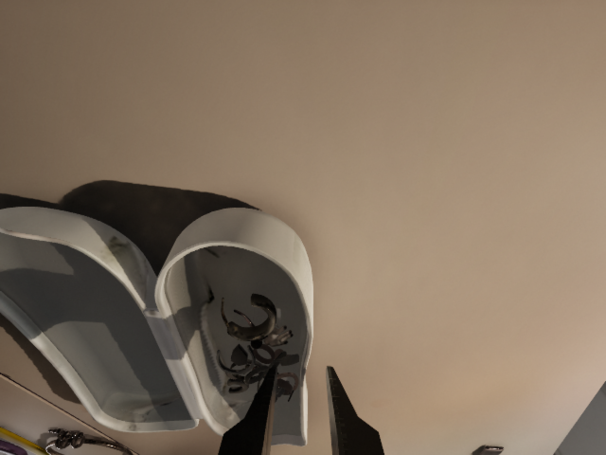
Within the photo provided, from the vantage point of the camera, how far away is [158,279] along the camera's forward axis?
89mm

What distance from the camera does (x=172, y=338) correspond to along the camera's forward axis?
0.371ft

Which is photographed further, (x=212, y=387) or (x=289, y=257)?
(x=212, y=387)

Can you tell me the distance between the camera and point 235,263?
114 mm

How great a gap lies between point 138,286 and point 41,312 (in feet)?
0.213

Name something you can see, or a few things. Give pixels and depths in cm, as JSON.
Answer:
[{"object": "hoop earring", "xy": [261, 329], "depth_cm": 12.9}, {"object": "silver bangle", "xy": [66, 439], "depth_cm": 20.9}]

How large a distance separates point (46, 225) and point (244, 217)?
0.063 meters

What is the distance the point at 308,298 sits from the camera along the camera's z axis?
0.297ft

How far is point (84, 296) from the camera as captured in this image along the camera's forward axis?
0.124m

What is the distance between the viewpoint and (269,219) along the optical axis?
3.68 inches

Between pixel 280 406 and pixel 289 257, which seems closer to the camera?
pixel 289 257

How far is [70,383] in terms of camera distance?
0.145 m

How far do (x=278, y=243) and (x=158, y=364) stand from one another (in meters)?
0.125

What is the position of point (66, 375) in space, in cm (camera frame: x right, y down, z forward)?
(-12.1, 7.6, 14.2)

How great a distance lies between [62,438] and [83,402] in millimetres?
98

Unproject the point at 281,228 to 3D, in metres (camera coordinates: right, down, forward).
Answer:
(-0.007, 0.000, 0.094)

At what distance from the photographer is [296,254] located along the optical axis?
0.302 ft

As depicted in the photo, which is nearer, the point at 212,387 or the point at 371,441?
the point at 371,441
